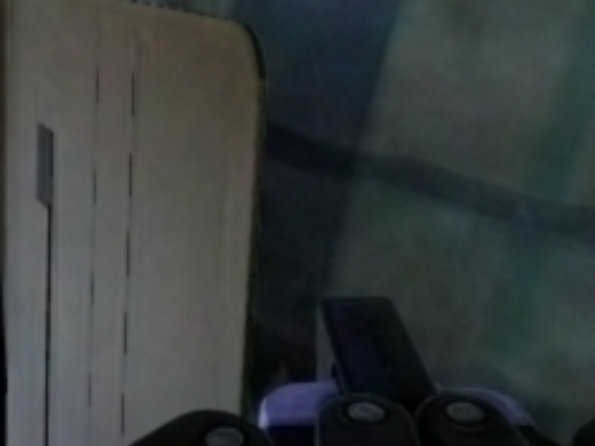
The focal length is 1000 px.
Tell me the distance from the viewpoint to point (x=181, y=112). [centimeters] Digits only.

25.3

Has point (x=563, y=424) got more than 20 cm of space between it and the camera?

Yep

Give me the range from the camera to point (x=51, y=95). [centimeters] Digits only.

35.4

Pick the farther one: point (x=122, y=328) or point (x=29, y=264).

point (x=29, y=264)

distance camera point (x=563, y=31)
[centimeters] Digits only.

30.0

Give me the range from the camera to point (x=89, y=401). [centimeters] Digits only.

33.7

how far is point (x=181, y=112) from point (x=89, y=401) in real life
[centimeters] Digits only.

12.8

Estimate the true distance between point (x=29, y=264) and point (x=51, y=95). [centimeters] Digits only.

7.9

